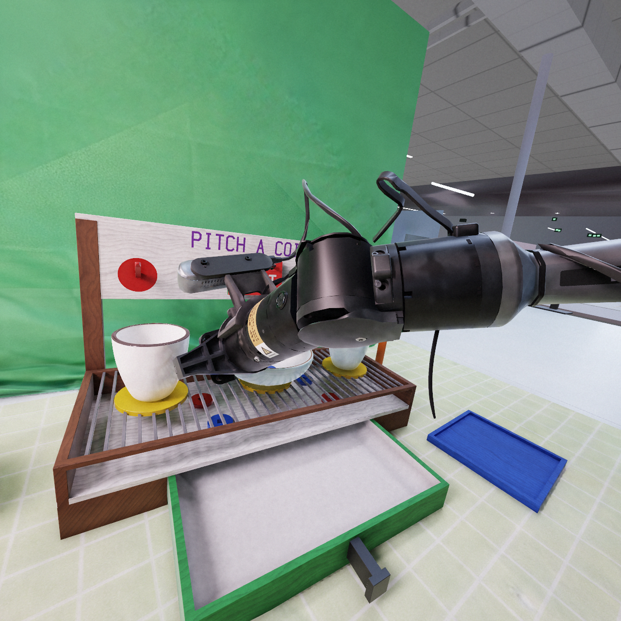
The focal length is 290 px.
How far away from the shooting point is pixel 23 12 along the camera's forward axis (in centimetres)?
34.8

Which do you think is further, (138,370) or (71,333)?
(71,333)

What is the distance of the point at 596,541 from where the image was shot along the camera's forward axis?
0.304 m

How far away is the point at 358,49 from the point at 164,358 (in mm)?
700

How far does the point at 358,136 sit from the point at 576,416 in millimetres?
734

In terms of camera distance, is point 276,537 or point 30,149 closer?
point 276,537

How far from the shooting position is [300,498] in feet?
0.989

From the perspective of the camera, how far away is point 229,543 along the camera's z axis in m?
0.249

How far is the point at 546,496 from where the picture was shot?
342 millimetres

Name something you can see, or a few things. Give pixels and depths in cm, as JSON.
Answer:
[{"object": "white cup", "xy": [149, 351], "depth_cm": 28.7}, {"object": "blue tray", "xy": [466, 439], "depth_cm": 43.8}]

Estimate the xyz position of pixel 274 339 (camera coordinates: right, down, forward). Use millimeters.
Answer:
(-27, 22, 213)

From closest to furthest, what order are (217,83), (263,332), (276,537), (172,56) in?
(263,332) < (276,537) < (172,56) < (217,83)

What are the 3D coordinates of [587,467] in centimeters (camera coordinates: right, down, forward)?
(40.6, 23.0, 41.8)

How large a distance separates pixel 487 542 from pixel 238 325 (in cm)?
32.8

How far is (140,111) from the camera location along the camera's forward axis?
0.427 metres

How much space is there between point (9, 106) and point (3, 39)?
2.81 inches

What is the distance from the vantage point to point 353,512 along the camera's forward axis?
29.3 centimetres

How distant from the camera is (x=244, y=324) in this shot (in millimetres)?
245
